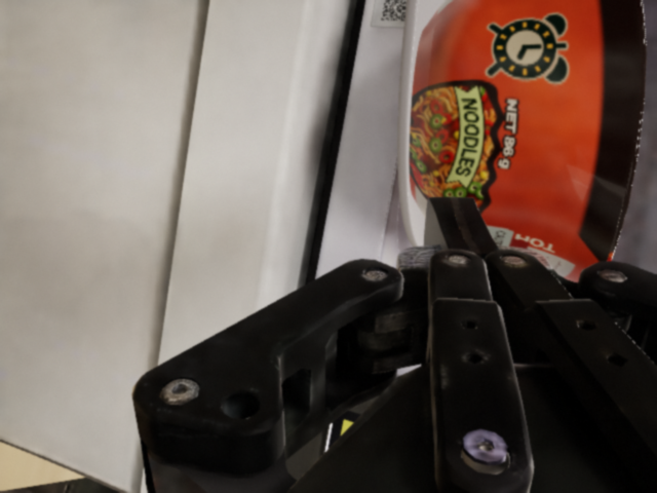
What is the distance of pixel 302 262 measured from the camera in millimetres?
324

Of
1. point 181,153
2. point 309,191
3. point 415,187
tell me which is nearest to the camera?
point 415,187

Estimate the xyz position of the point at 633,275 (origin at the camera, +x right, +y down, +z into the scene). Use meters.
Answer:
(0.062, 0.006, 0.120)

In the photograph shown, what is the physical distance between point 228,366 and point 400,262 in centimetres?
5.6

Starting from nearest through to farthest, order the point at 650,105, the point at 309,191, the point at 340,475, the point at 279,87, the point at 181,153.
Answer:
the point at 340,475
the point at 279,87
the point at 181,153
the point at 309,191
the point at 650,105

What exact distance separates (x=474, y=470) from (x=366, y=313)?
5.1cm

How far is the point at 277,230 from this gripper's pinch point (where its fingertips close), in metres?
0.124

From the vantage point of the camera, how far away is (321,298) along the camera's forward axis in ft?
0.371

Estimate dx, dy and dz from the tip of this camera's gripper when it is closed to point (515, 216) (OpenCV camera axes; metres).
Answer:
(0.035, -0.007, 0.048)

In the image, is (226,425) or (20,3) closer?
(226,425)

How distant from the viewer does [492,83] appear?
0.206 metres

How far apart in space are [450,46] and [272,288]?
0.138 meters

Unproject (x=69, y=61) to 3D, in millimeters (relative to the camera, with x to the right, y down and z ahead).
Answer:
(-141, -101, 320)

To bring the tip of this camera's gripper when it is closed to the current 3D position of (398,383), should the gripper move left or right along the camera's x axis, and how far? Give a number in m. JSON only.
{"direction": "left", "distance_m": 0.023}

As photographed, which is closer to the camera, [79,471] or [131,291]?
[131,291]

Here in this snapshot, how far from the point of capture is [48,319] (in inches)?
13.01

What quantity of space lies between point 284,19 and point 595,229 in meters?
0.164

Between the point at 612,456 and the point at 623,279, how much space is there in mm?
49

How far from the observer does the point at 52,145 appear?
32.5 cm

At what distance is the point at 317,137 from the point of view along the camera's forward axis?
1.025 ft

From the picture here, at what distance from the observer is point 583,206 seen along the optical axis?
206 millimetres

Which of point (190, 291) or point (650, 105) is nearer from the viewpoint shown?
point (190, 291)

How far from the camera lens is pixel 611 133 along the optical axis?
195mm

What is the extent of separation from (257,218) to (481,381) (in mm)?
204

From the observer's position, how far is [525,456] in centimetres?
7.3

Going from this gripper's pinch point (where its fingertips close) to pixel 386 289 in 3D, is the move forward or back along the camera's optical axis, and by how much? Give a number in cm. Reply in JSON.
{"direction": "back", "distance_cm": 5.5}

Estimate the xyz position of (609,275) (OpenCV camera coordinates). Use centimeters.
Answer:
(5.7, 0.6, 12.0)
